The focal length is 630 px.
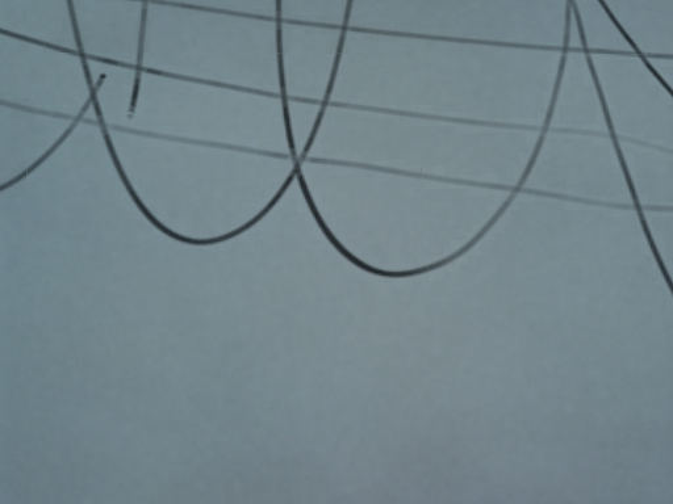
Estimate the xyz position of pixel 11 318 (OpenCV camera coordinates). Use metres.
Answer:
(-0.076, 0.016, 0.148)

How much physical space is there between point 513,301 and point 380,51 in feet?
0.25

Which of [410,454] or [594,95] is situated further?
[594,95]

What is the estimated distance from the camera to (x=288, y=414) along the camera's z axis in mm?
143

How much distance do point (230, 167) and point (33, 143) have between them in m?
0.05

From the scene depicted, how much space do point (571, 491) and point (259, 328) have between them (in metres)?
0.08

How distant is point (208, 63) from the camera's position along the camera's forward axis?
17.0 cm

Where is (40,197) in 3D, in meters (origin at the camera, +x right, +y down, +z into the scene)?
(-0.074, -0.014, 0.157)

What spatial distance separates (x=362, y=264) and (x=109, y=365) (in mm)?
64

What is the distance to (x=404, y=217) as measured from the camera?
0.520ft

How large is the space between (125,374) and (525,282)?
97mm

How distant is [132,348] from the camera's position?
5.78 inches

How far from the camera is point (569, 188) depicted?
0.16 metres

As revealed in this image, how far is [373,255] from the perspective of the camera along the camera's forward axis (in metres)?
0.15

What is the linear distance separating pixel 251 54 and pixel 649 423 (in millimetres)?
136

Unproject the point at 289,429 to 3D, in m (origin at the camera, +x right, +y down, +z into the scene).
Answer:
(-0.011, 0.040, 0.142)

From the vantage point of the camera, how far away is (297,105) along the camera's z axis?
0.17 m

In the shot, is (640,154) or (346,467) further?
(640,154)

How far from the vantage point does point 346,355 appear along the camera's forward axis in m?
0.15

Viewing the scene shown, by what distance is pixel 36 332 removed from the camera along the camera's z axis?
147 millimetres

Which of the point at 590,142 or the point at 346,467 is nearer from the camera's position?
the point at 346,467
